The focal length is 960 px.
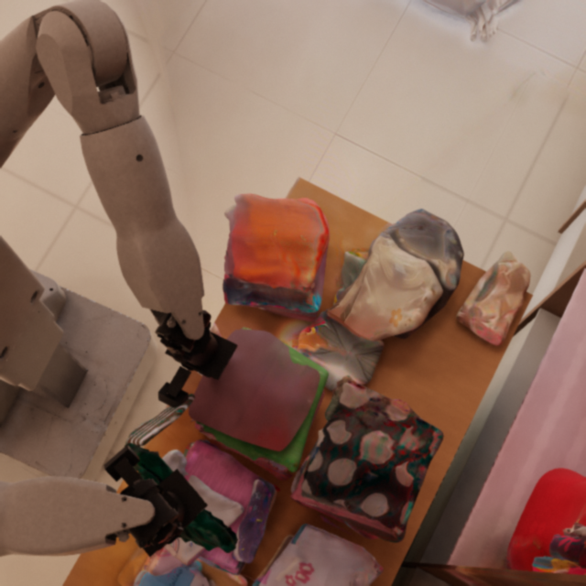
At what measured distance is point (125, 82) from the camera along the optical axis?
1.36 m

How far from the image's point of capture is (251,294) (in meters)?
2.00

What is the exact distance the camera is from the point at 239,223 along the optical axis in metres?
1.94

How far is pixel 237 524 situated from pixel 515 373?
1.21m

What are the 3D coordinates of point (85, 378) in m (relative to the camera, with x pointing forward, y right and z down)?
(2.772, -0.596, 0.246)

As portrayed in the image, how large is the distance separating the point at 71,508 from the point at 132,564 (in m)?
0.83

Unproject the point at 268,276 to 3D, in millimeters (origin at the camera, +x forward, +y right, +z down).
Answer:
(1913, -48, -34)

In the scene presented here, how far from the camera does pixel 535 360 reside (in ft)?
8.83

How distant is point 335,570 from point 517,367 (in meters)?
1.11

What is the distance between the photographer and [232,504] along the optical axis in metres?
1.73

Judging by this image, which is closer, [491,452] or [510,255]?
[510,255]

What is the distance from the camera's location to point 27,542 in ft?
3.71

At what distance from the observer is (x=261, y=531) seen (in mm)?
1730

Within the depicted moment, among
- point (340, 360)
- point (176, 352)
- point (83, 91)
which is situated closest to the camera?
point (83, 91)

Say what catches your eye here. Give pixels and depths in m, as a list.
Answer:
- beige-pink outfit [479, 309]: 2.046 m
- orange shirt [265, 234]: 1.922 m
- black polka dot shirt [381, 450]: 1.664 m

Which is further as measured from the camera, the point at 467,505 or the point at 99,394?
the point at 99,394

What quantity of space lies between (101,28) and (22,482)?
1.957ft

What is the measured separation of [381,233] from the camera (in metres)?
2.05
